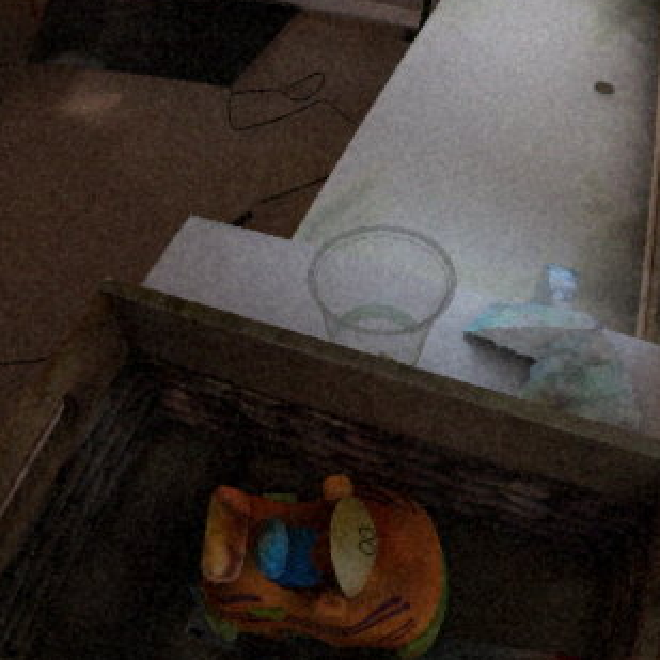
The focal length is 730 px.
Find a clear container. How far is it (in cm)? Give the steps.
Position in the image: (385, 287)
Edges: (309, 267), (445, 308)
Span in the image = √((445 − 309)² + (308 − 267)²) = 142 px
Real span ≈ 8.9 cm
Distance from the camera = focal length × real span ÷ span in the image = 730 × 8.9 ÷ 142 = 45.8 cm
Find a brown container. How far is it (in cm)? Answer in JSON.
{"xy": [567, 547], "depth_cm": 38.8}
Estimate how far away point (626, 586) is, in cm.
33.7
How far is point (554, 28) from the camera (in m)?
1.28
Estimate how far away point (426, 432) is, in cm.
34.3
